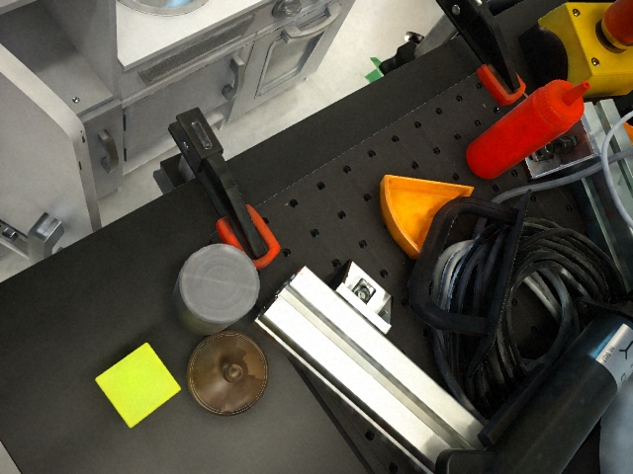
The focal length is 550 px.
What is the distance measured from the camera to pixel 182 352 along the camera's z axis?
1.122 feet

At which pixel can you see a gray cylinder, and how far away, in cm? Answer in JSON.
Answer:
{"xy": [212, 286], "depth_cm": 29.7}

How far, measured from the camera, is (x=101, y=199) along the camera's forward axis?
3.480 ft

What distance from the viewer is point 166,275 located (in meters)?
0.352

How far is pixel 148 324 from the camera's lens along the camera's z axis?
340 mm

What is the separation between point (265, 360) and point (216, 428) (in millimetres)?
50

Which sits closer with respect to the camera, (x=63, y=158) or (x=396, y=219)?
(x=63, y=158)

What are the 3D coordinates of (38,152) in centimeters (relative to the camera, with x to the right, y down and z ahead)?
(-14.2, -4.3, 28.2)

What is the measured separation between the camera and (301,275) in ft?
1.065

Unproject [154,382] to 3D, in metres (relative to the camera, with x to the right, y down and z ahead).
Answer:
(-0.081, 0.073, 0.276)

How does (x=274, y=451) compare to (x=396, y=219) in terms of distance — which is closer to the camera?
(x=274, y=451)

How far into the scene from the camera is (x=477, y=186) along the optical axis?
435mm

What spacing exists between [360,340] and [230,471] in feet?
0.367

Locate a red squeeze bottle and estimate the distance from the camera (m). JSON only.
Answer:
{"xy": [484, 155], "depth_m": 0.418}

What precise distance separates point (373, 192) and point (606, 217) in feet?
0.661

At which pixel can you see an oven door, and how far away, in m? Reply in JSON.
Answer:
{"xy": [275, 55], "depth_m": 1.015}

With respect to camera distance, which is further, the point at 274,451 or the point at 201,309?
the point at 274,451

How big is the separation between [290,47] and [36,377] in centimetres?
84.6

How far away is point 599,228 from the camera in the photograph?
1.457 ft

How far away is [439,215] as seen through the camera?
385mm
